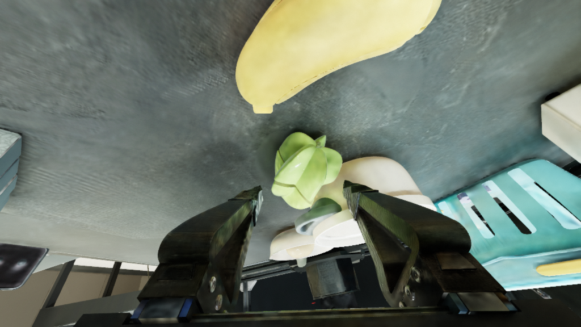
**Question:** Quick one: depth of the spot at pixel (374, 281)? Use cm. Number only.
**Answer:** 62.6

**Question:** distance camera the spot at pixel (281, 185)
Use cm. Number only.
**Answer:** 13.3

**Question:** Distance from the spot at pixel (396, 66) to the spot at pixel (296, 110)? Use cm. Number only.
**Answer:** 6.4

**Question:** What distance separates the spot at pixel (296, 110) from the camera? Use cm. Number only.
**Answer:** 12.3

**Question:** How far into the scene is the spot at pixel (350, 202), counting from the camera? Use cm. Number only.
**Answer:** 13.0

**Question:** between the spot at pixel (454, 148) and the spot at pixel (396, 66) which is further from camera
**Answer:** spot at pixel (454, 148)

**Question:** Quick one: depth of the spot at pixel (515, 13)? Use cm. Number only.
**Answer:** 9.6

